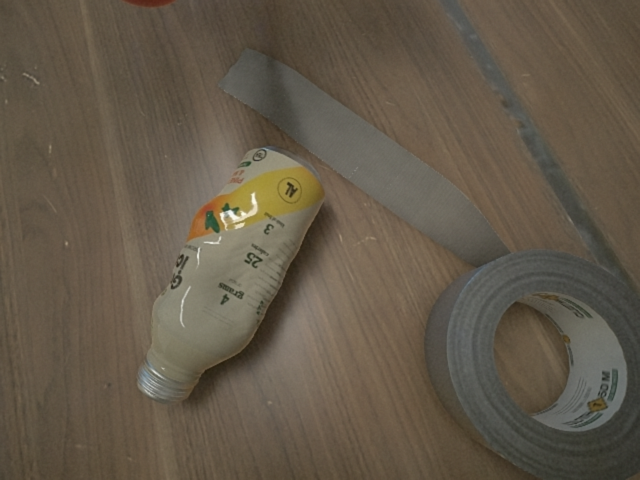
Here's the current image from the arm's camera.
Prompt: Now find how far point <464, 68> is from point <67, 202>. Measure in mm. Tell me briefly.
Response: Just about 375 millimeters.

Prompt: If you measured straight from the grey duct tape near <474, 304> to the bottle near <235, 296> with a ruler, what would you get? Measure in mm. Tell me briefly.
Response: About 149 millimeters apart.

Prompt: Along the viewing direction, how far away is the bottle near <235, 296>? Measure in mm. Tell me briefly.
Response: About 212 millimeters.

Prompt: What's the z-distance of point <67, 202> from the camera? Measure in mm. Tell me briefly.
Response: Close to 287 millimeters.

